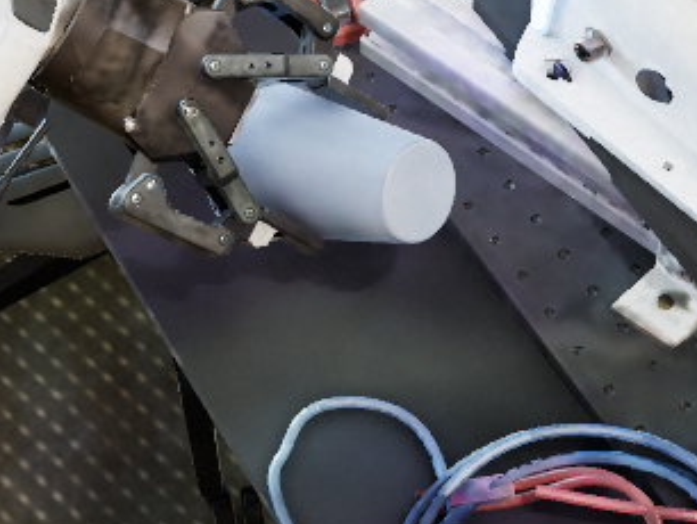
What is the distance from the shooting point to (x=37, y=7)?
0.723 metres

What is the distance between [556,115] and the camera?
0.874 meters

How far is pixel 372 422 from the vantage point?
0.850m

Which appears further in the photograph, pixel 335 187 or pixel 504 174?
pixel 504 174

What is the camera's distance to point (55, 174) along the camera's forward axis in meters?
1.235

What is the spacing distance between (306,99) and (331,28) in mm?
39

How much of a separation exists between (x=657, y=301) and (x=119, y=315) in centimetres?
90.4

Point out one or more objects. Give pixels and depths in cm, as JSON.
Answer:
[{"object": "cable hank", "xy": [632, 459], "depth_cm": 80.9}]

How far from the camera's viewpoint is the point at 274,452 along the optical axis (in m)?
0.843

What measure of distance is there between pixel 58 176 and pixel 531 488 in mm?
535

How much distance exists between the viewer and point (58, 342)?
166.0 cm

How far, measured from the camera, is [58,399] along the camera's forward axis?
162.8 centimetres

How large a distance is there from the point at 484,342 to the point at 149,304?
0.177m

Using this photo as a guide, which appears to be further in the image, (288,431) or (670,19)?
(288,431)

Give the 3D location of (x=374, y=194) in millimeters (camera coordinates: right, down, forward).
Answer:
(12, -31, 788)

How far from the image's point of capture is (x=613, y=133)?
0.846 metres

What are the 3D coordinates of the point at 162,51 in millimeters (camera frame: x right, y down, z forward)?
(-86, -97, 772)

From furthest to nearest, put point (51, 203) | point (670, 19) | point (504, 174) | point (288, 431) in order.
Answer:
point (51, 203) > point (504, 174) > point (288, 431) > point (670, 19)
